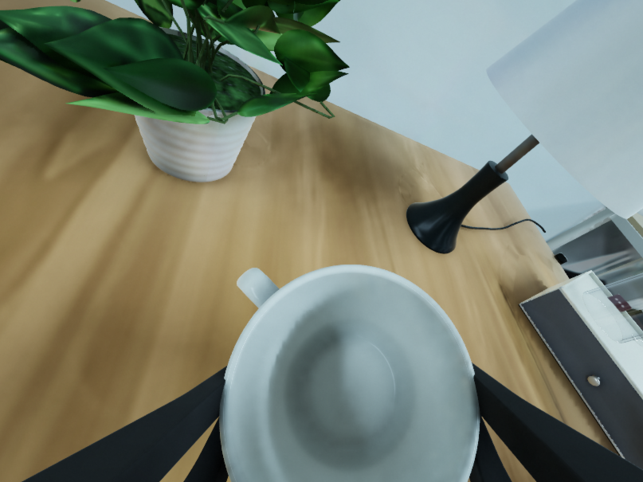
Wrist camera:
closest between the surface at (331, 378) and the surface at (184, 140) = The surface at (331, 378).
the white ceramic cup near (354, 367)/the surface at (617, 407) farther from lens = The surface at (617, 407).
the green plant near (138, 68) or the surface at (231, 143) nearer camera = The green plant near (138, 68).
depth of the surface at (358, 320) = 15 centimeters.
the surface at (291, 92) observed depth = 21 centimeters.
point-to-point distance the green plant near (138, 68)–the white ceramic cup near (354, 367) = 21 centimeters.
the surface at (613, 154) distance from viewpoint = 17 centimeters.
